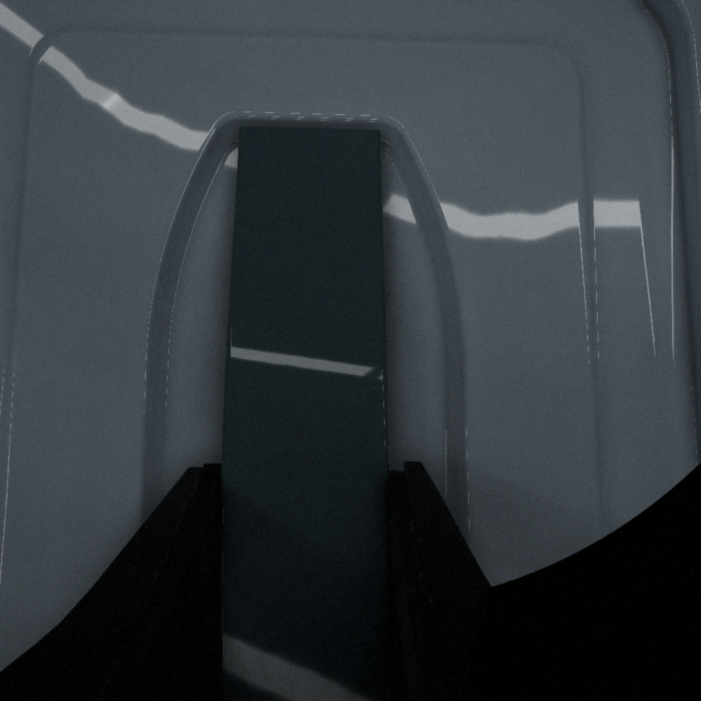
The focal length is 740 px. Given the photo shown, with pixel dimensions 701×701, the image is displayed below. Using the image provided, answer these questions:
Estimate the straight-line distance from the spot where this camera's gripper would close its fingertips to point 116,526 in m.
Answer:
0.031

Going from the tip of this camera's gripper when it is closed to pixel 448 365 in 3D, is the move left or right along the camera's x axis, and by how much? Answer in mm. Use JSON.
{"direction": "right", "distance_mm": 23}

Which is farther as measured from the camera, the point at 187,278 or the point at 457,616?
the point at 187,278

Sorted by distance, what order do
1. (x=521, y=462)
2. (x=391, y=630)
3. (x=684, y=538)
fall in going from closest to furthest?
(x=684, y=538) < (x=391, y=630) < (x=521, y=462)

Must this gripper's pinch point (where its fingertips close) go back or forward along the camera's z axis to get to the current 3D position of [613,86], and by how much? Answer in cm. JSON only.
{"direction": "forward", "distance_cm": 2.5}

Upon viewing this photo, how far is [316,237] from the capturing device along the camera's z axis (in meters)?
0.119

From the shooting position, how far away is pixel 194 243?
0.416 feet

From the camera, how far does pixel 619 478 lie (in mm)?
126

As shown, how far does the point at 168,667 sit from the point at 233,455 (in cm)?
3.4

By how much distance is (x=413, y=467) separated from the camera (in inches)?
4.24

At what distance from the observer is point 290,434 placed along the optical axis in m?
0.107

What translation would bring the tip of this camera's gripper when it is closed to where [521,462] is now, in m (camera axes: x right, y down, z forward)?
(0.035, -0.003, 0.010)

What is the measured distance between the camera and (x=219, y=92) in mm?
129

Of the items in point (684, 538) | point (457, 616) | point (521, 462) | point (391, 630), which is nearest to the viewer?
point (684, 538)

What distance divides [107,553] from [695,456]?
0.099m

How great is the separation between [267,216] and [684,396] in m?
0.079

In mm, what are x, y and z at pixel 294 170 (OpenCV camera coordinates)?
(-9, -30, 124)

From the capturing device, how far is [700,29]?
13.5 centimetres

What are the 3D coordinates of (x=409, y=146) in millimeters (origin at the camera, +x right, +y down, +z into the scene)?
(10, -35, 128)

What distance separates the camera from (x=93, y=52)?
5.16 inches

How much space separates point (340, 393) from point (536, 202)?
0.169 ft

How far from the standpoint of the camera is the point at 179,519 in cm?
9.4

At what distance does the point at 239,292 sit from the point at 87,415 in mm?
32

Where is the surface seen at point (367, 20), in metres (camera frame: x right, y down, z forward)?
(0.003, -0.061, 0.137)

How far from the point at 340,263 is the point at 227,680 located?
6.3 centimetres

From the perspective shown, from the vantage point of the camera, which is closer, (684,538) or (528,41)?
(684,538)

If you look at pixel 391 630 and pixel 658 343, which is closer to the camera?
pixel 391 630
